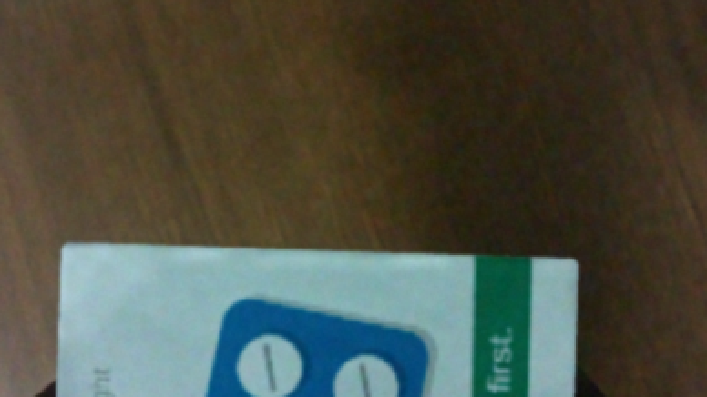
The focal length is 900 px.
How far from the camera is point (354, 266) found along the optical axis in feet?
0.286

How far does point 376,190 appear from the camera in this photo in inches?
7.52

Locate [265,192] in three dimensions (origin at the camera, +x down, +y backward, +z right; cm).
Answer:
(-0.1, -19.2, -1.9)

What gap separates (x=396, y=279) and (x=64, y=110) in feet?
0.424

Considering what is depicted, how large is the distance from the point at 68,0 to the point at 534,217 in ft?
0.362

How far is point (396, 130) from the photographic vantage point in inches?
7.53

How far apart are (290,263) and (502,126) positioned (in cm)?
11.2

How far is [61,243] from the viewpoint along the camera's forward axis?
193 millimetres

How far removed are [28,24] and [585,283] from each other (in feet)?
0.432

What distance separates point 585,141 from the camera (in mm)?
190

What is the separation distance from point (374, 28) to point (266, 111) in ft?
0.095

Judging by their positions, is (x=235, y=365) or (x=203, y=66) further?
(x=203, y=66)

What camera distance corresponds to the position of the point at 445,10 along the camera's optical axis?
0.629 ft

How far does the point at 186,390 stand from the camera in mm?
85

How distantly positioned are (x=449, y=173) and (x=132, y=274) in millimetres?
113

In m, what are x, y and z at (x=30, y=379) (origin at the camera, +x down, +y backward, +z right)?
(0.039, -0.193, -0.070)

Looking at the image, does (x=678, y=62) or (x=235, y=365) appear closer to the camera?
(x=235, y=365)

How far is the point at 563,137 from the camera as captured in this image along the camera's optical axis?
19.0cm

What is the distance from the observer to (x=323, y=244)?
19.1 cm

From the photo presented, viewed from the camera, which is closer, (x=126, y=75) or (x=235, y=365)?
(x=235, y=365)

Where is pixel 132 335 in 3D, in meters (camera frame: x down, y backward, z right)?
(0.013, -0.086, -0.021)
